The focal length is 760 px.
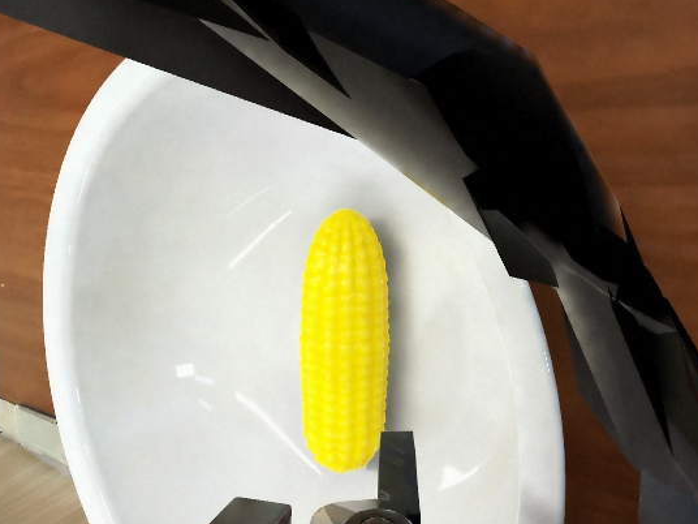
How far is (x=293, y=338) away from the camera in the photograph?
0.971 feet

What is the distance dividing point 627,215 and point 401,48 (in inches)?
7.95

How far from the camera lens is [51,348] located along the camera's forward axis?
11.29 inches

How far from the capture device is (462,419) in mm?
246

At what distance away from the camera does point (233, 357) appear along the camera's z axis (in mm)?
306

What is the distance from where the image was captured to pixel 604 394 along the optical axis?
0.067 ft

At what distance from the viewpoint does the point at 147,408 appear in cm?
29.6

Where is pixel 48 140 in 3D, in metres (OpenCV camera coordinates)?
(-0.159, -0.065, 0.411)

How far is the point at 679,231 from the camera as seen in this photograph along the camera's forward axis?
0.644 ft

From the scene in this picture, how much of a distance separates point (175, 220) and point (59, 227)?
0.040 metres

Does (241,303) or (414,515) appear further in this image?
(241,303)

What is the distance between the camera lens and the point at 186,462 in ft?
0.967

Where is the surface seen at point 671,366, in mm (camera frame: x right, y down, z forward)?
(7, 2, 17)

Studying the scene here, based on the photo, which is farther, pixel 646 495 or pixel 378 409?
pixel 378 409

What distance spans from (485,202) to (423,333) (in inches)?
9.34

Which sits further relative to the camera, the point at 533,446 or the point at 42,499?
the point at 42,499

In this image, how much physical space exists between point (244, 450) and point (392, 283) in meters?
0.095
